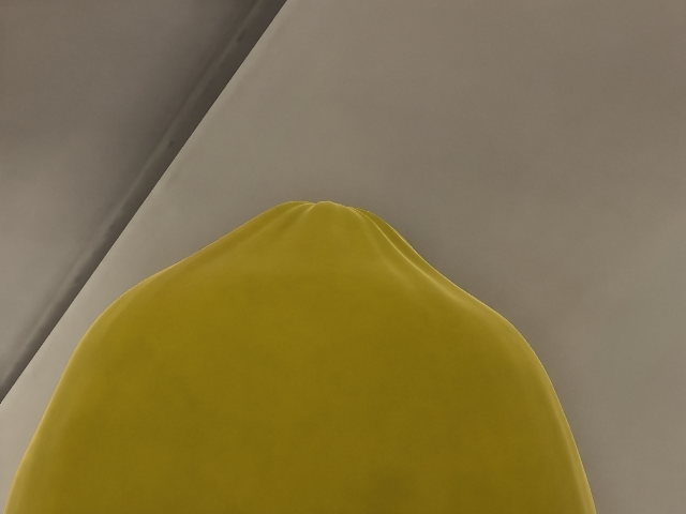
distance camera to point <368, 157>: 6.5 inches
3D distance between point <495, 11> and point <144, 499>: 5.1 inches
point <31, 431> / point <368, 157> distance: 3.9 inches
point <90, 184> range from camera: 6.9 inches
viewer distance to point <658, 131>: 5.9 inches
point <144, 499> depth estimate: 2.4 inches
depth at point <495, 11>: 6.3 inches
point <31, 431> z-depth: 7.1 inches
